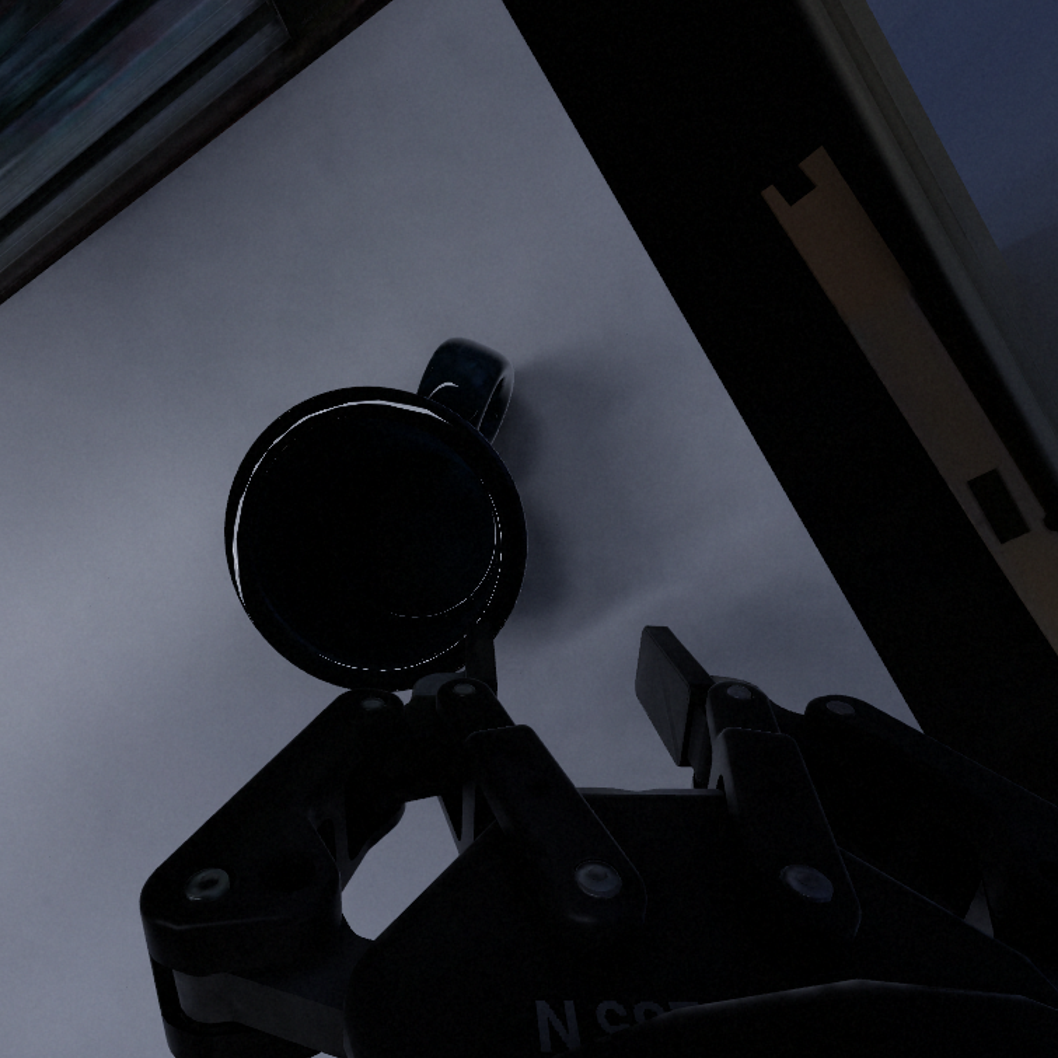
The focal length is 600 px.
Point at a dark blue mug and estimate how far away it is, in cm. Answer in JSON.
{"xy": [360, 593], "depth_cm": 28.4}
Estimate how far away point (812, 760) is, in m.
0.12
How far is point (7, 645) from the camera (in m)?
0.32
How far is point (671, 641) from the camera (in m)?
0.16
